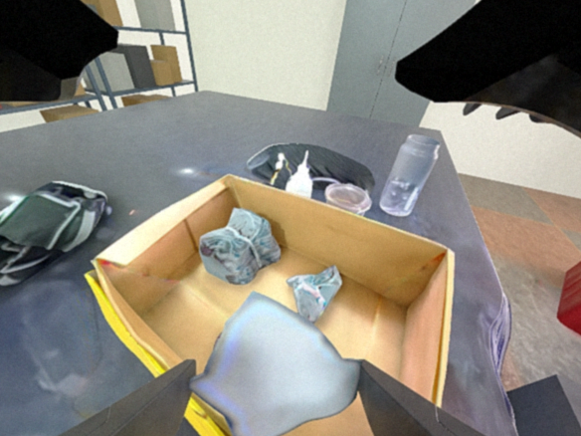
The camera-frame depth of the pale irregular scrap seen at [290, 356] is 8.5 cm.
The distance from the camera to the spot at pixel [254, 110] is 115.1 cm.
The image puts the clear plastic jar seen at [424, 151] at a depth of 43.8 cm.
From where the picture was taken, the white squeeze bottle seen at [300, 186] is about 42.3 cm away.
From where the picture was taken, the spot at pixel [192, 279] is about 28.5 cm away.
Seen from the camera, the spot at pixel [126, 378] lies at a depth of 22.6 cm.
